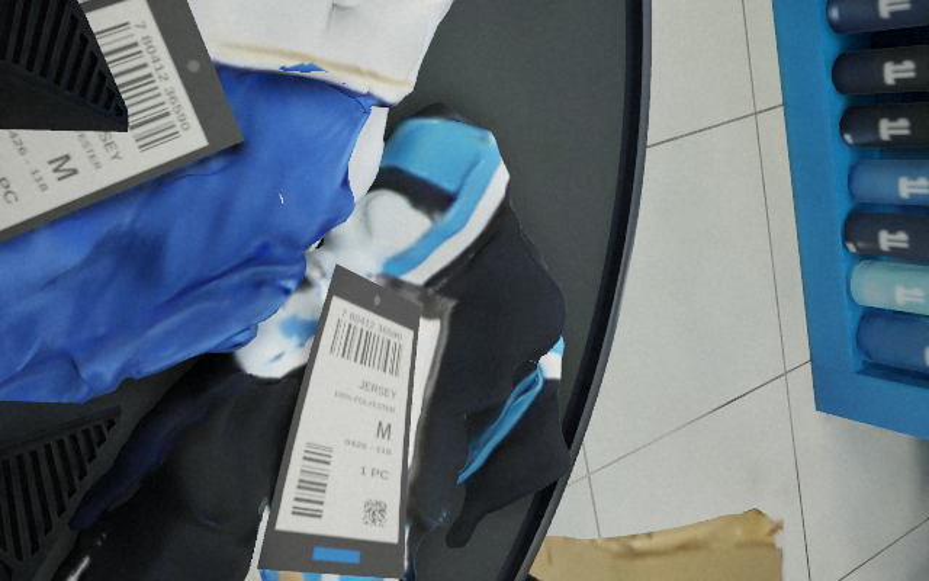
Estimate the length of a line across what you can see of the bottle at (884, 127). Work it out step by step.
True size ≈ 6.3 cm
Edges: (884, 104), (884, 146)
Apparent size = 146 − 104 = 42 px
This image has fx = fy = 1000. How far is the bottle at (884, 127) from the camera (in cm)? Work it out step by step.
Depth = focal length × true size / apparent size = 1000 × 6.3 / 42 = 150.0 cm
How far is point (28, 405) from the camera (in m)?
0.193
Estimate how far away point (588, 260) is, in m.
0.437
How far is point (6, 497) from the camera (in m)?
0.158
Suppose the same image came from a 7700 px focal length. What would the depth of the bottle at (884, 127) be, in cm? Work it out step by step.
Depth = focal length × true size / apparent size = 7700 × 6.3 / 42 = 1155.0 cm
